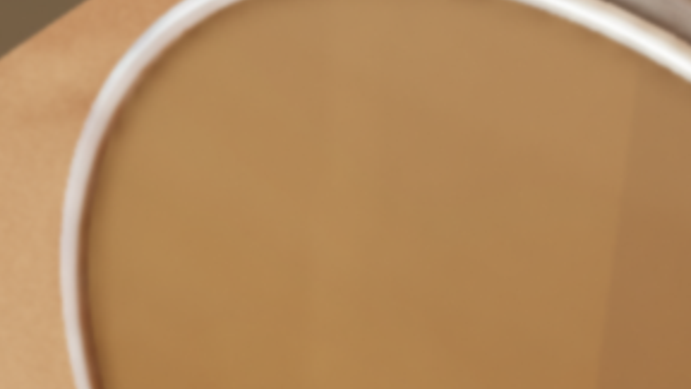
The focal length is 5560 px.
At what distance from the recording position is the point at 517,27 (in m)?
1.602

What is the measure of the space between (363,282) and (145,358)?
115 millimetres

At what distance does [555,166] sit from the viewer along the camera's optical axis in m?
1.624

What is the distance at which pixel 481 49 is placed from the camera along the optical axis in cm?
161.6

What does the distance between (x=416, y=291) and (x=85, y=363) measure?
157 millimetres

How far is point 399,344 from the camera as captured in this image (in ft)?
5.610

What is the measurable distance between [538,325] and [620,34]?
129 millimetres

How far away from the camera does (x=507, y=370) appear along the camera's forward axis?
1685 millimetres

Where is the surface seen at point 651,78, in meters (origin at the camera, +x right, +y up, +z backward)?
(0.087, 0.033, -1.579)

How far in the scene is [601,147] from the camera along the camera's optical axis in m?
1.608

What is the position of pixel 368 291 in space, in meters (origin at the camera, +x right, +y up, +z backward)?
(0.007, -0.030, -1.706)

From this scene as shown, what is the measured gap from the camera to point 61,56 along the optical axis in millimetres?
2142

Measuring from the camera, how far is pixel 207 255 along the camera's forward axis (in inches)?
68.67

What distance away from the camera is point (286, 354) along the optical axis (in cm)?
174.6

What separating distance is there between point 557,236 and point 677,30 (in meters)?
0.092

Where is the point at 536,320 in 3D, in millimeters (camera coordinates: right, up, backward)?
(57, -38, -1665)

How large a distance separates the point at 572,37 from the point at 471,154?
6.8 centimetres

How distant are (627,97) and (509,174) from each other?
62 millimetres
